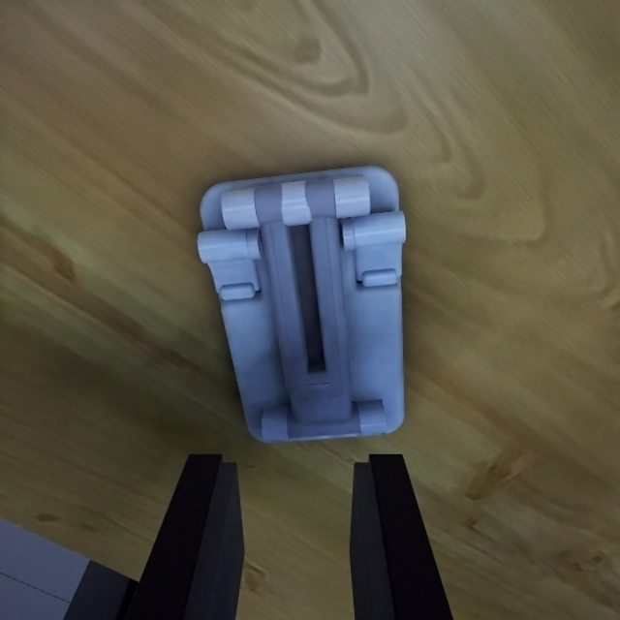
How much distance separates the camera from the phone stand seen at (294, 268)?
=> I'd say 152 mm.
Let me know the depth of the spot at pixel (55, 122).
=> 148 mm.
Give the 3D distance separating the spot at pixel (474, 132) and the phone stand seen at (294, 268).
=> Approximately 73 mm.
